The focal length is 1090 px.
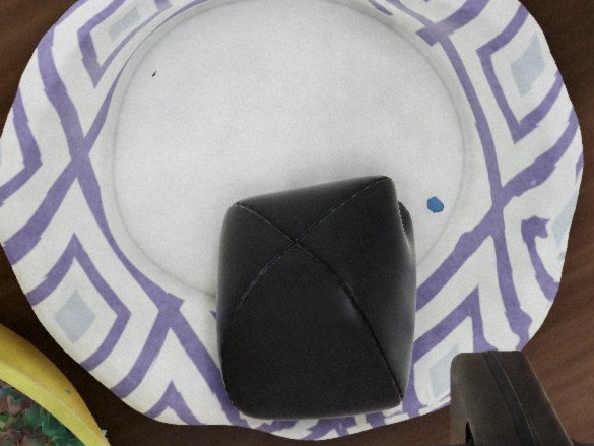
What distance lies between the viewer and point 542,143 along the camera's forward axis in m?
0.271

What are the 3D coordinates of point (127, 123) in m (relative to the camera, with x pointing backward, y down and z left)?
(-0.302, -0.027, 0.047)

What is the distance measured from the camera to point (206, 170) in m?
0.307

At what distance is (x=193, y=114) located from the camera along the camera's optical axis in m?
0.301

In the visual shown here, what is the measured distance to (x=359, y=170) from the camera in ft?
1.007

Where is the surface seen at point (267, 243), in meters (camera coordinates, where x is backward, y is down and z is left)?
(-0.282, 0.005, 0.008)

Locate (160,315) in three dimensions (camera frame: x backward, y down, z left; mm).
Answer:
(-309, 26, 38)

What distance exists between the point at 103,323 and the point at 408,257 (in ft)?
0.274

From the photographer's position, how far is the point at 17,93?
260mm

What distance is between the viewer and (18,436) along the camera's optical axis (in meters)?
0.303

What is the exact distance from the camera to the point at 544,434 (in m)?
0.137

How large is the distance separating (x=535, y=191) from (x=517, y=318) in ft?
0.116

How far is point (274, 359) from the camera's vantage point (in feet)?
0.899

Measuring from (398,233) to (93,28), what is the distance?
0.093 meters

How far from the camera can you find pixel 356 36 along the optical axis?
293 mm

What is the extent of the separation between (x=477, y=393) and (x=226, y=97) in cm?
16.7
